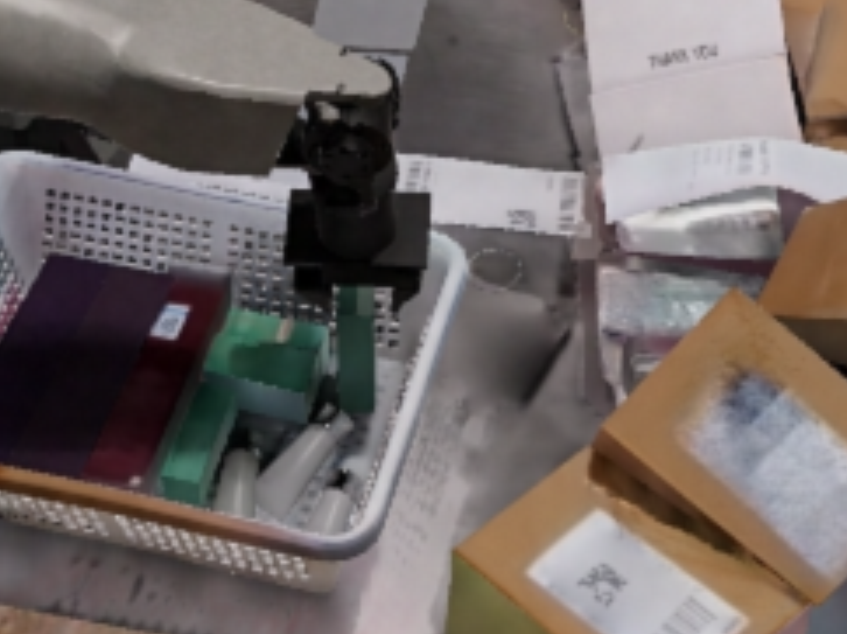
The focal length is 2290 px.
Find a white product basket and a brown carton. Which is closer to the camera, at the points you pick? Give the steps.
White product basket: pixel (29, 180), depth ≈ 182.1 cm
Brown carton: pixel (775, 439), depth ≈ 153.2 cm
Comparison: 153.2 < 182.1
Closer: brown carton
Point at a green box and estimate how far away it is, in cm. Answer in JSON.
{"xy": [348, 373], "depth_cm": 172.9}
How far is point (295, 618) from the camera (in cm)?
162.7
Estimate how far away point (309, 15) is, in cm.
211.7
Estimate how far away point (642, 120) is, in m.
1.881
